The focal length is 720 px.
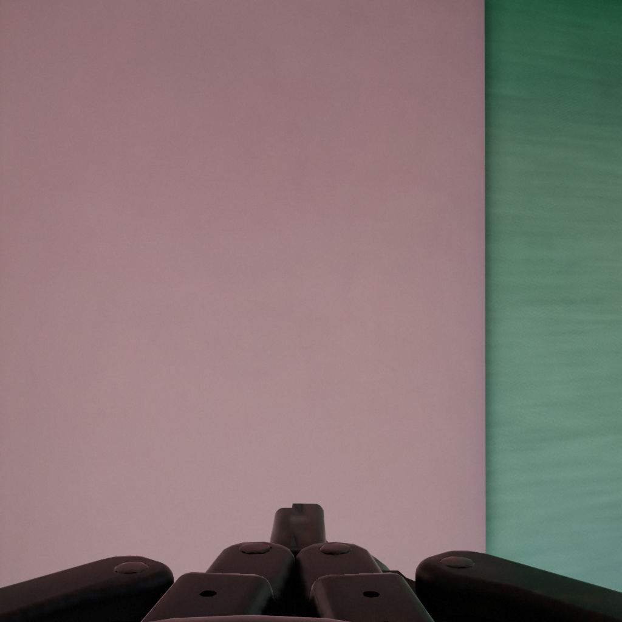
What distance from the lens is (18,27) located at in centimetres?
38.1

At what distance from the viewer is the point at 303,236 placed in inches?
16.96

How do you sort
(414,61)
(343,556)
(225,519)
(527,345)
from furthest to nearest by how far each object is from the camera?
(527,345), (414,61), (225,519), (343,556)

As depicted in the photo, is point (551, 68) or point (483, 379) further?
point (551, 68)

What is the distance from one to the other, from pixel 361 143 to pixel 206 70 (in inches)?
4.03

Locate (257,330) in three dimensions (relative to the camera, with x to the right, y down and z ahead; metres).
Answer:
(-0.031, 0.011, 0.419)

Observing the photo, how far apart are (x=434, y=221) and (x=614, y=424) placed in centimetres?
21.2

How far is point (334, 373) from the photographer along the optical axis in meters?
0.434

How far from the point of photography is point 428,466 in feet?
1.488

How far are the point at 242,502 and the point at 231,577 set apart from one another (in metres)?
0.333

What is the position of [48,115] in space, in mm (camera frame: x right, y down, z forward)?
(-140, -104, 385)

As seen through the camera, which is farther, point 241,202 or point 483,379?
point 483,379

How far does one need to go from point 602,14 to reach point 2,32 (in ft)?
1.368

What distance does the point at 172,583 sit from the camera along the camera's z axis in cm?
10.7

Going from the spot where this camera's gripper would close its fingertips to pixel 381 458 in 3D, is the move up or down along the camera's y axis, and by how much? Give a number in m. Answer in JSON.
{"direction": "down", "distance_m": 0.038}

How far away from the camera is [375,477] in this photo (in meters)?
0.441

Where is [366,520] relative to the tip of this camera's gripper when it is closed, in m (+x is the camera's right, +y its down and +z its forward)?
(0.036, 0.075, 0.280)

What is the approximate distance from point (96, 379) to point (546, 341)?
0.308 metres

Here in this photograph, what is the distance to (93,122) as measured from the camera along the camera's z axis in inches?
15.44

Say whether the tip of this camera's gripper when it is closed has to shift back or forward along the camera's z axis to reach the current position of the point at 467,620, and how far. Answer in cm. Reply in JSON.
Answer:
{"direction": "back", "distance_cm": 5.6}

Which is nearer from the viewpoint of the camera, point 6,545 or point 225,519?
point 6,545

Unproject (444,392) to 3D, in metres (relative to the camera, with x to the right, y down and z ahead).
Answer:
(0.085, 0.052, 0.459)

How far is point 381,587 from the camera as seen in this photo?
0.284ft

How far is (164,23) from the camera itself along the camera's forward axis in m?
0.407

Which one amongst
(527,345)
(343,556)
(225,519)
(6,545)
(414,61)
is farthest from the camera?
(527,345)

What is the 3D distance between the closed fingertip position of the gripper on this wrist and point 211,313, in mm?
263

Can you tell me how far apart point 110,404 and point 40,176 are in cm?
12.7
